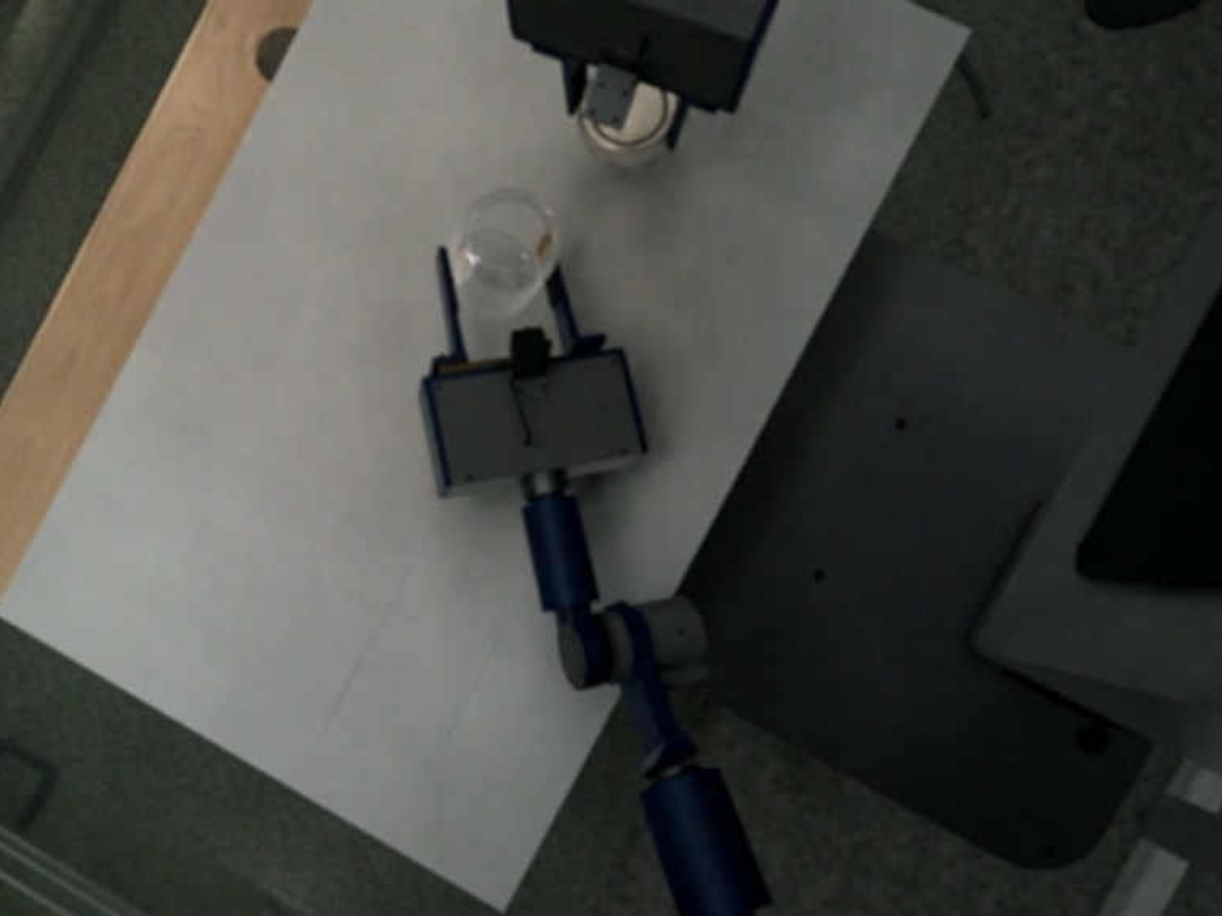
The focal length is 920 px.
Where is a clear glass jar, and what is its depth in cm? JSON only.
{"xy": [494, 241], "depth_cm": 73.6}
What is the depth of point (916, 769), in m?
0.94
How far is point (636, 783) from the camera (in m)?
1.33
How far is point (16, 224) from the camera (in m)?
1.46
